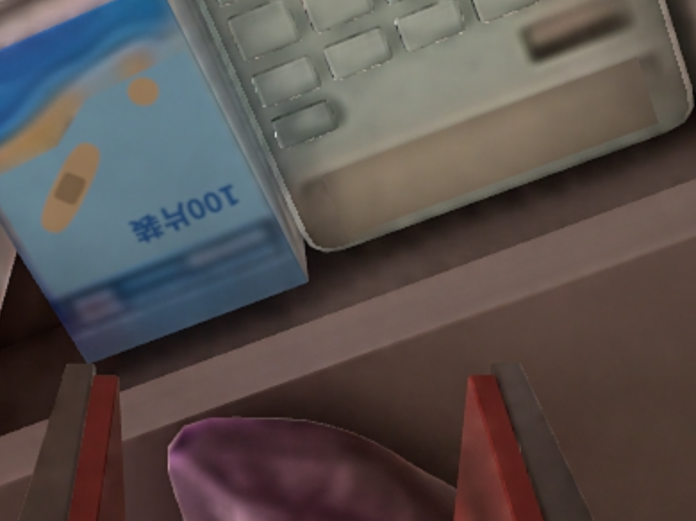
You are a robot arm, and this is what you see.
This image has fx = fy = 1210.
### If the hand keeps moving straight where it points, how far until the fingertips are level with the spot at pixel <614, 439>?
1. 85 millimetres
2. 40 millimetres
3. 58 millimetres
1

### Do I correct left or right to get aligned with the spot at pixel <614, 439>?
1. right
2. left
1

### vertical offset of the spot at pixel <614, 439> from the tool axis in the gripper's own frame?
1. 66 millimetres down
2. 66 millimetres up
1

